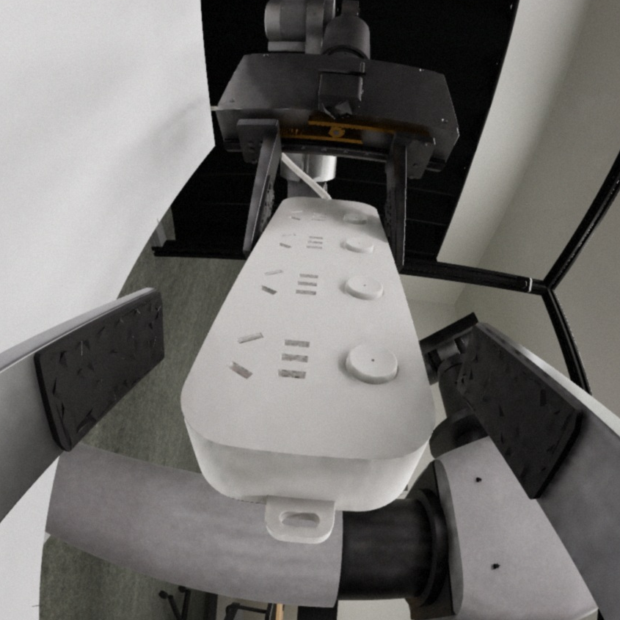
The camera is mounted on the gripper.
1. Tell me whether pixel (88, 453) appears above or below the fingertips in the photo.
below
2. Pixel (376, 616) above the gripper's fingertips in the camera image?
no
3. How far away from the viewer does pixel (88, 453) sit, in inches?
13.1
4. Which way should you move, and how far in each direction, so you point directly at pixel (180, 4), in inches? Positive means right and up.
(-6.4, 12.4)
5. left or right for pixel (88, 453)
left
